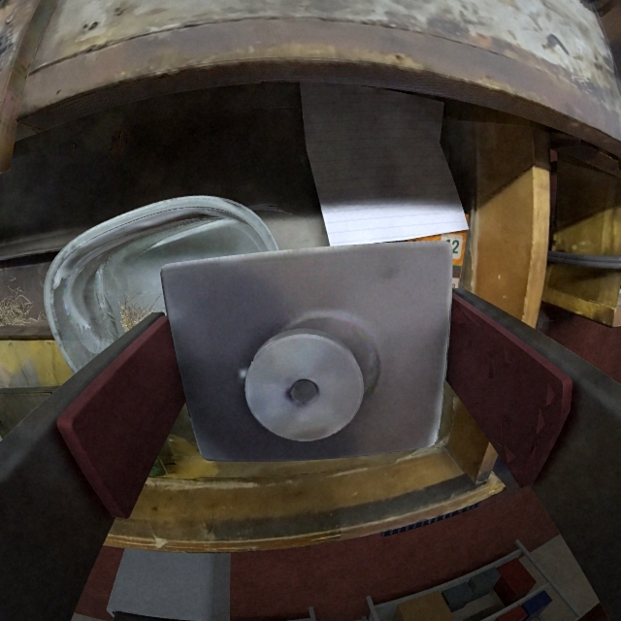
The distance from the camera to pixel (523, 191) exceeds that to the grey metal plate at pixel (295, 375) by 3.7 inches.
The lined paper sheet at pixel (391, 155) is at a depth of 7.8 inches.
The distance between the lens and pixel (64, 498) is 1.2 inches.
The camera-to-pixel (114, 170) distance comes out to 7.3 inches.
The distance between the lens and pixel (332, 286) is 2.6 inches.
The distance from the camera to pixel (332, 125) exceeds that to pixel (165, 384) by 5.0 inches.
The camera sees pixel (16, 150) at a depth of 6.3 inches.
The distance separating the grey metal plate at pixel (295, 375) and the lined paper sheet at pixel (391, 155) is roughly 7.4 inches.
